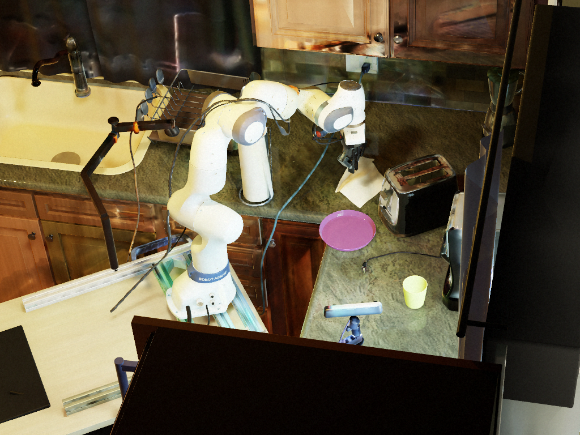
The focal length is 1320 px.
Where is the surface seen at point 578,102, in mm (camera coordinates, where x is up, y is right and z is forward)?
(240, 604, 2766)

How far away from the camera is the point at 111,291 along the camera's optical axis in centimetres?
431.9

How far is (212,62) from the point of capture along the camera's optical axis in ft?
15.862

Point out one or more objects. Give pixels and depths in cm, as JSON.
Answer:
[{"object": "purple plate", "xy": [342, 238], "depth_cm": 432.0}, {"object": "white paper towel roll", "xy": [256, 165], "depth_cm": 435.2}, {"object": "yellow-green cup", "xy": [414, 299], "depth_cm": 403.4}]

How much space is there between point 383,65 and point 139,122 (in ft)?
2.975

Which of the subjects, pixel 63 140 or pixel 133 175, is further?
pixel 63 140

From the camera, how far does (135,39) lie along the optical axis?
4815mm

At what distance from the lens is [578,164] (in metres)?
2.626

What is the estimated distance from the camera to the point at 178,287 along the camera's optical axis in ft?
13.635

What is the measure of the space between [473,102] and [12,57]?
5.741ft

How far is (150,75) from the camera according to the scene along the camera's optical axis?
4.930 meters

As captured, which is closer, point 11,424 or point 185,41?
point 11,424

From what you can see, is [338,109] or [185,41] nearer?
[338,109]

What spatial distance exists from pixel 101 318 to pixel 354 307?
2.984 feet

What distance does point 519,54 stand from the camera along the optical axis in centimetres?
405.2

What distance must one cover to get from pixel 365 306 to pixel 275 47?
957 millimetres

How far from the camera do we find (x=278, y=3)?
4.128 meters

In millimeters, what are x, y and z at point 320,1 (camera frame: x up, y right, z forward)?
(666, 95, 4080)
